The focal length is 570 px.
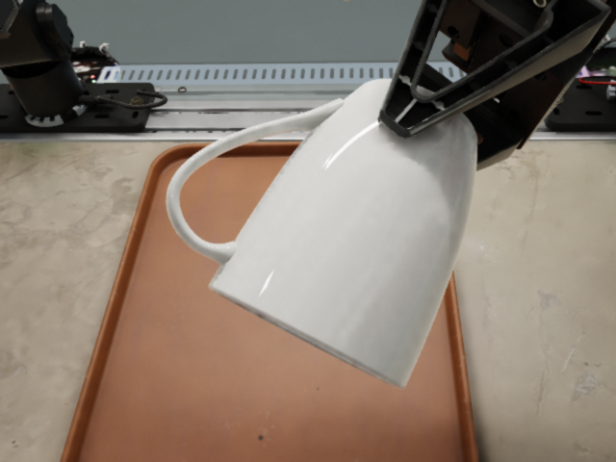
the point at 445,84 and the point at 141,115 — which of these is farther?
the point at 141,115

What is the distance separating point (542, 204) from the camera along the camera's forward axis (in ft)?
1.627

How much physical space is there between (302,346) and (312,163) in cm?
24.5

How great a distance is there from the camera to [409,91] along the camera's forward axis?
20.1cm

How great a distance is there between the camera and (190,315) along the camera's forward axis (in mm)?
446

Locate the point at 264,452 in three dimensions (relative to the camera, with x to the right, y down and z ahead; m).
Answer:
(-0.029, 0.147, 0.377)

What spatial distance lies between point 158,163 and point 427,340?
0.297 meters

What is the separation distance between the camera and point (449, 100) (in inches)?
7.86

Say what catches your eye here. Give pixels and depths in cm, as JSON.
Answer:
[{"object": "white mug", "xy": [331, 254], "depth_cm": 18.5}]

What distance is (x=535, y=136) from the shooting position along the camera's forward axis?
55.4 cm

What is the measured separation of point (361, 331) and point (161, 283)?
31.5cm

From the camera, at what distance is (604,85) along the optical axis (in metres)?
0.578

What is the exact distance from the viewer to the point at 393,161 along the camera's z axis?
195 mm

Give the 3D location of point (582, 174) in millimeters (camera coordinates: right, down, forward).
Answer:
(251, -51, 515)

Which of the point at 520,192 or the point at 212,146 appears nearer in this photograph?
the point at 212,146

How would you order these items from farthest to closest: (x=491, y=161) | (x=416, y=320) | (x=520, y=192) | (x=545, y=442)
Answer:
(x=520, y=192), (x=545, y=442), (x=491, y=161), (x=416, y=320)

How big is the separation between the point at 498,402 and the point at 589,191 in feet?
0.739

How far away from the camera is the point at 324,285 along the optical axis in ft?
0.597
